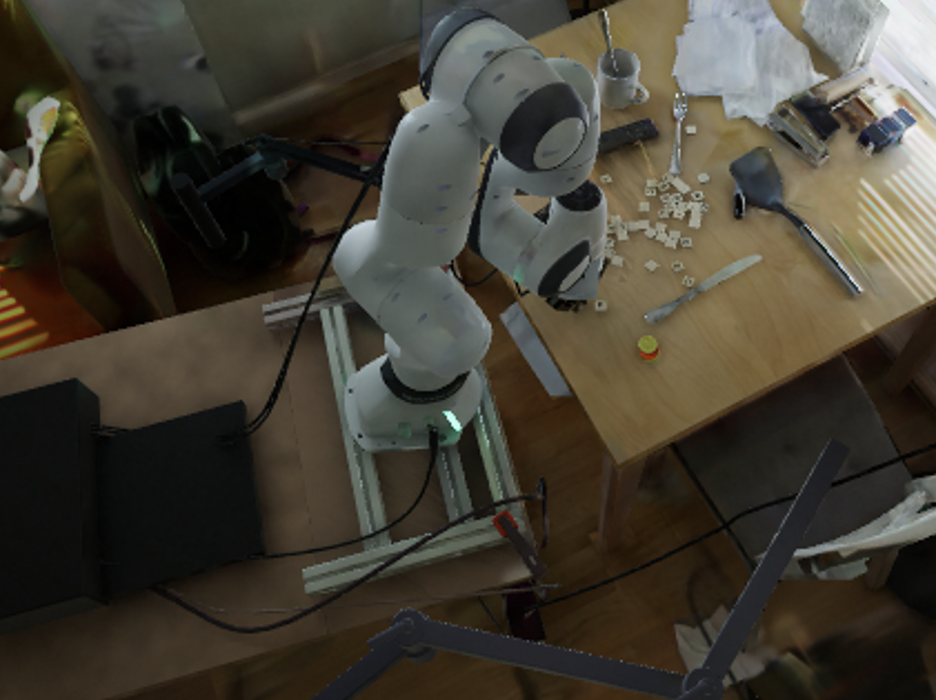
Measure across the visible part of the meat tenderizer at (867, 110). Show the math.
True size ≈ 17.2 cm
Edge pixels: (838, 78), (894, 141)
Size in pixels = √((894 − 838)² + (141 − 78)²) = 84 px
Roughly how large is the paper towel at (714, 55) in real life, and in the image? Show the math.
True size ≈ 16.3 cm
Edge pixels: (676, 55), (755, 55)
Size in pixels = 755 − 676 = 79 px
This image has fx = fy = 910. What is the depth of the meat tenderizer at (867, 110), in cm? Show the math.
Distance from the camera = focal length × true size / size in pixels = 910 × 17.2 / 84 = 186.3 cm
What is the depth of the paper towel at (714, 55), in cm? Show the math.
Distance from the camera = focal length × true size / size in pixels = 910 × 16.3 / 79 = 187.8 cm
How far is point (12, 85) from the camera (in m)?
2.21
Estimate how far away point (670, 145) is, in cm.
181.9
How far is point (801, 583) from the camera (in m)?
2.12
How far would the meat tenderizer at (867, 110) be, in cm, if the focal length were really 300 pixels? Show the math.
Distance from the camera = focal length × true size / size in pixels = 300 × 17.2 / 84 = 61.4 cm
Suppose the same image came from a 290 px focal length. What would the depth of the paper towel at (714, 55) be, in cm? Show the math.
Distance from the camera = focal length × true size / size in pixels = 290 × 16.3 / 79 = 59.8 cm
